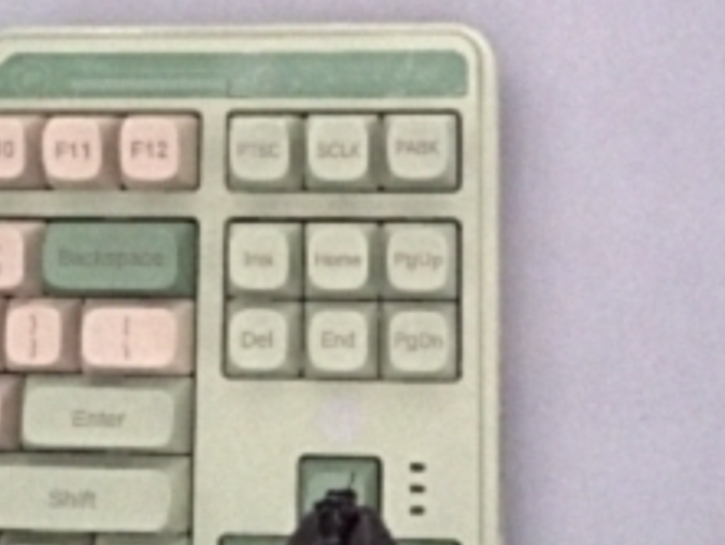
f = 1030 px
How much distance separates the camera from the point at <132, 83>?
25.6 cm
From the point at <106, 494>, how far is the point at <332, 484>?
5.4 cm
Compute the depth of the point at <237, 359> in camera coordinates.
25.0 cm
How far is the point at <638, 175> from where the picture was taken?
27.7 cm
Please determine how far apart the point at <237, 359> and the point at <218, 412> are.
1.5 cm
